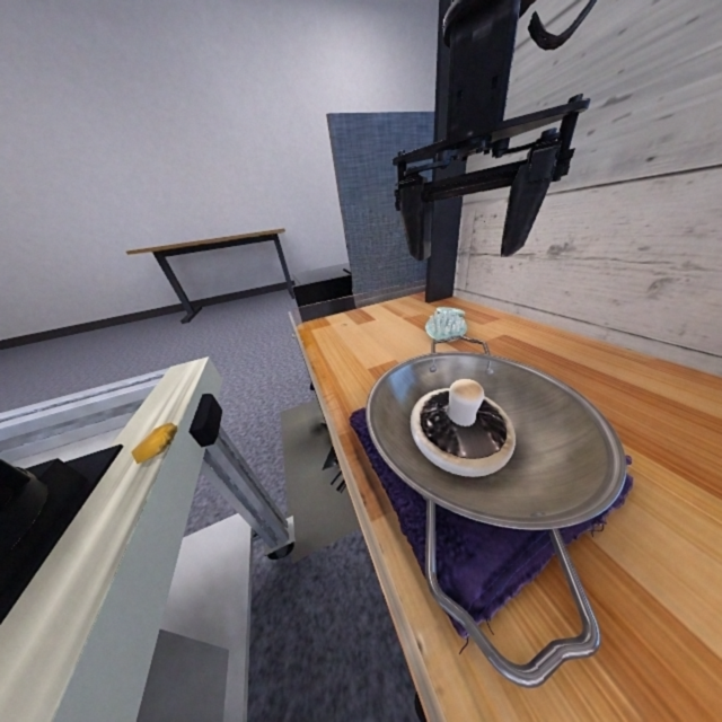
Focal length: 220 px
Query: distance camera the light blue brush at (436, 329)
Tell me briefly.
Result: The light blue brush at (436, 329) sits about 23.7cm away.
Query: distance camera point (440, 359)
Tell me briefly.
Result: Point (440, 359) sits about 14.2cm away.
Query: distance camera the wok at (573, 459)
Tell me briefly.
Result: The wok at (573, 459) sits about 8.8cm away.
